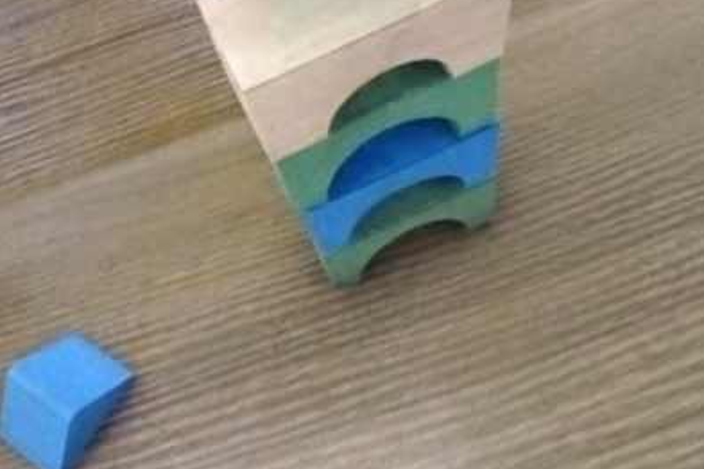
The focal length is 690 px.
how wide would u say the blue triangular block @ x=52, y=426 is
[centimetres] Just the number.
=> 3.4
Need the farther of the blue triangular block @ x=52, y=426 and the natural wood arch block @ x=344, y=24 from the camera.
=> blue triangular block
